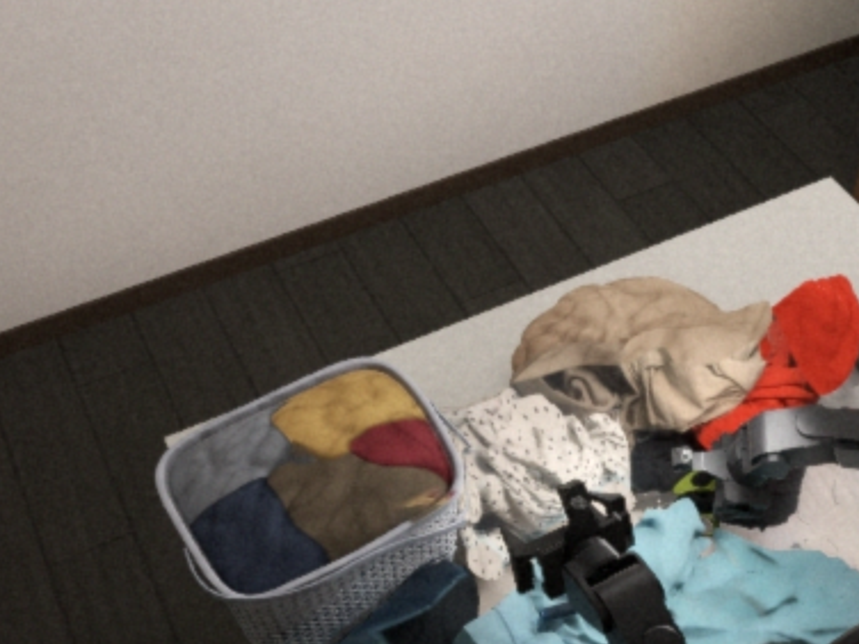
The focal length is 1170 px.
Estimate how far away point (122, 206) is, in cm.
266.2
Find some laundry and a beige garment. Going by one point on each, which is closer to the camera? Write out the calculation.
Laundry: pixel (304, 485), depth: about 137.9 cm
Beige garment: pixel (679, 373), depth: about 160.8 cm
Depths: 137.9 < 160.8
Closer to the camera: laundry
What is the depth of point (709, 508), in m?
1.644
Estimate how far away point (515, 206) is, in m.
3.134
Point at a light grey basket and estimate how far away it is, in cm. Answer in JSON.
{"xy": [323, 594], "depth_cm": 138.8}
